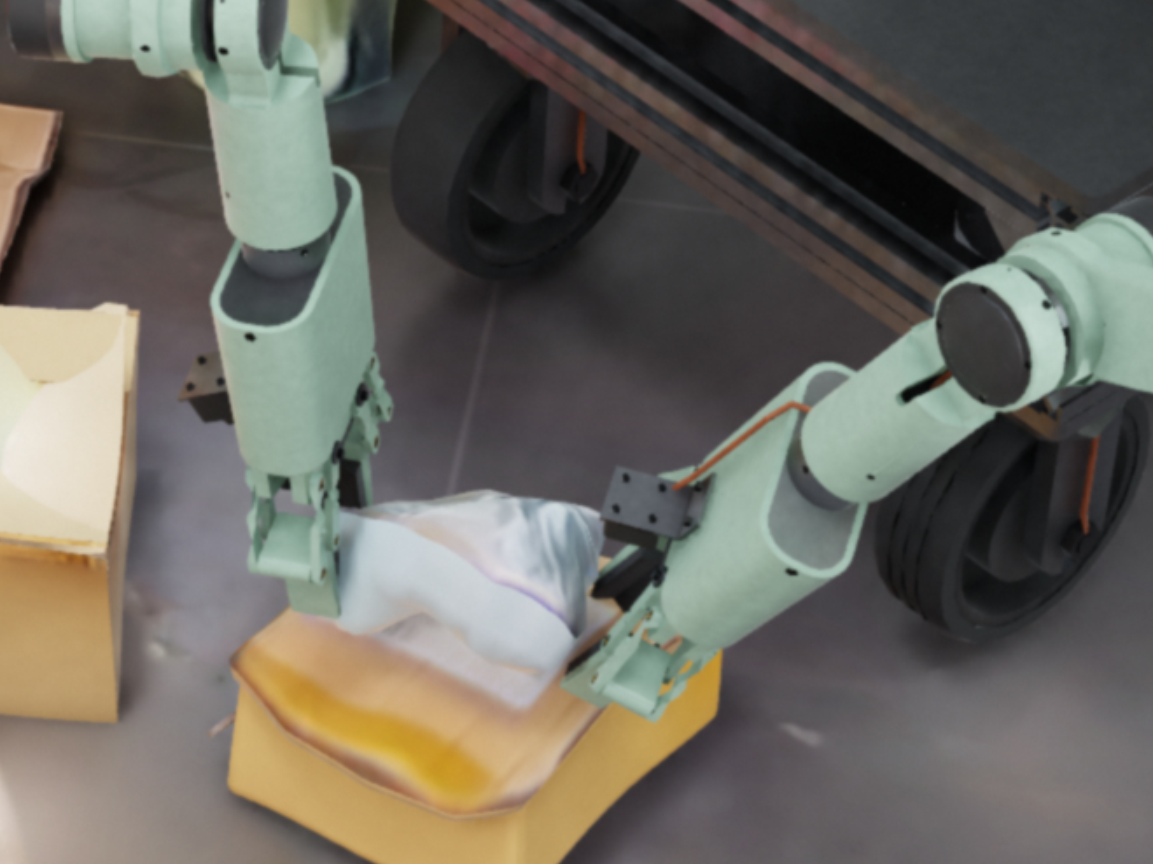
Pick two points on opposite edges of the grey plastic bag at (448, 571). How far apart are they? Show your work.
True size: about 11.2 cm
Edges: (339, 554), (585, 594)
Apparent size = sqrt((585 - 339)^2 + (594 - 554)^2) = 249 px
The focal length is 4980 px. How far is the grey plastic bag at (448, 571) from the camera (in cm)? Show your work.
Distance = focal length * true size / apparent size = 4980 * 11.2 / 249 = 224.0 cm
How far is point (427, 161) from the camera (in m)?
2.495
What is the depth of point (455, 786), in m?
2.191
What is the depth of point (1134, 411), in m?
2.350
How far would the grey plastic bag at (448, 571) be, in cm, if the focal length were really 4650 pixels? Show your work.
Distance = focal length * true size / apparent size = 4650 * 11.2 / 249 = 209.2 cm
